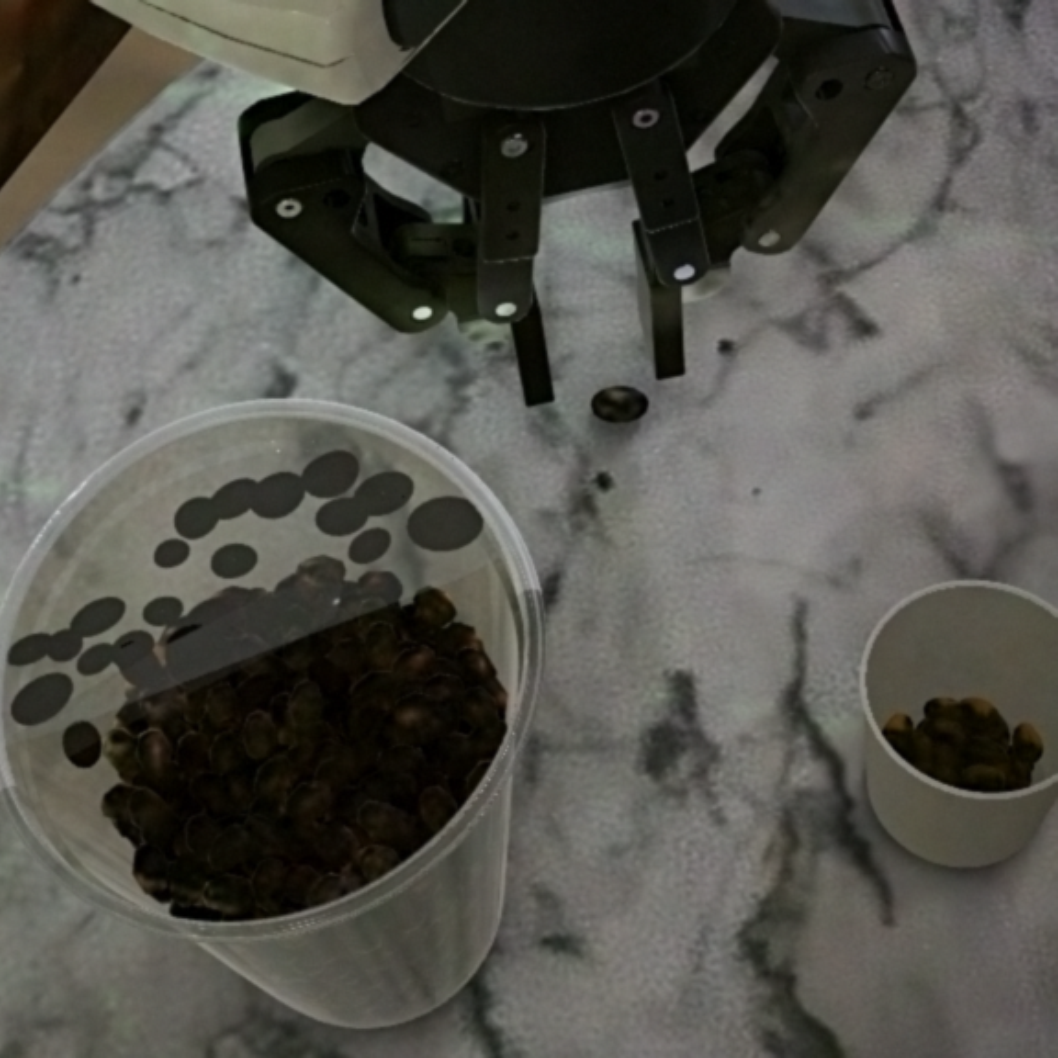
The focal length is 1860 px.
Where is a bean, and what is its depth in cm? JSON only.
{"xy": [616, 399], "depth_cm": 46.8}
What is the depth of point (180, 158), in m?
0.543
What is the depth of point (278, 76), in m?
0.257
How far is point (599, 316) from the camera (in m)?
0.488
